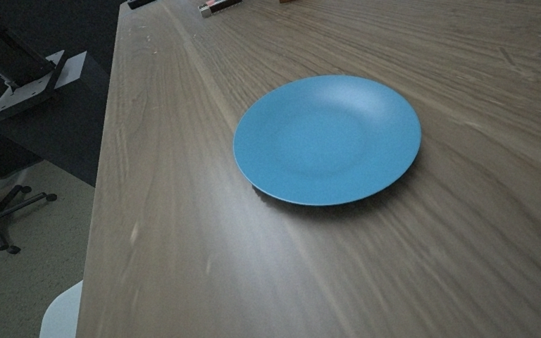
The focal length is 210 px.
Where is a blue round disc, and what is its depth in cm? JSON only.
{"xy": [327, 120], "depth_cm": 12.6}
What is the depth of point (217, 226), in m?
0.10
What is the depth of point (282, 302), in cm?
7.9
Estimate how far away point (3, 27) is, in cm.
28.4
